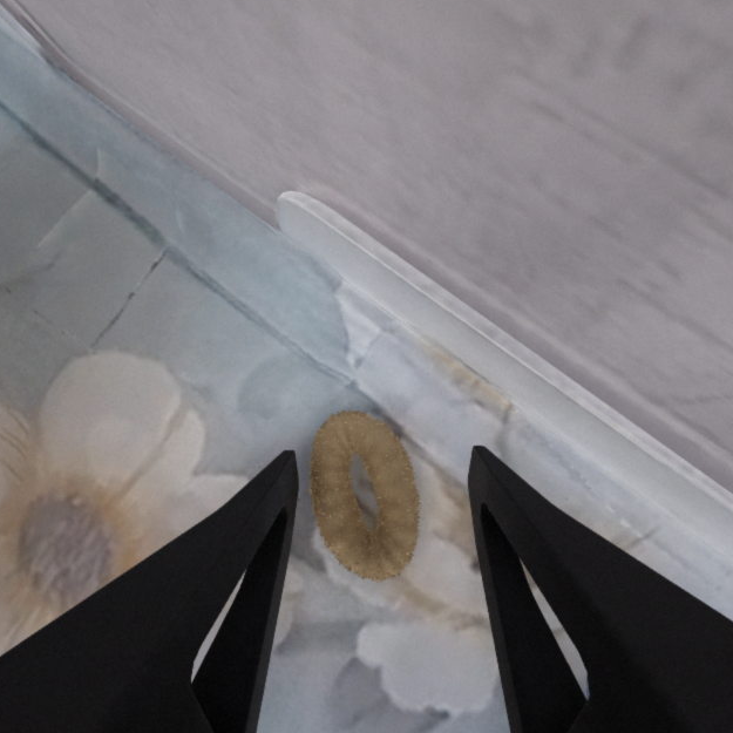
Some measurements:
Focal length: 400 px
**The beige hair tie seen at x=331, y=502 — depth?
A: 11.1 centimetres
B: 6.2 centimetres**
A

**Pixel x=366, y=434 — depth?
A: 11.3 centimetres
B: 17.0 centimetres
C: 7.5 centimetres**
A

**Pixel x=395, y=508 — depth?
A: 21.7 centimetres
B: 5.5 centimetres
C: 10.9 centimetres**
C

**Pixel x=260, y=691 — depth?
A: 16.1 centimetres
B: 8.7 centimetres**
B

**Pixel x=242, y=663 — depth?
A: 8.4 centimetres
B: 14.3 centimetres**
A

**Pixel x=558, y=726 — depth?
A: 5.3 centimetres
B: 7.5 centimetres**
B

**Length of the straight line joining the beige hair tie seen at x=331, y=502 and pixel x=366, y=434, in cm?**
2.1 centimetres

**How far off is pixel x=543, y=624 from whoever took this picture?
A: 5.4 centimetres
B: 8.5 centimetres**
B

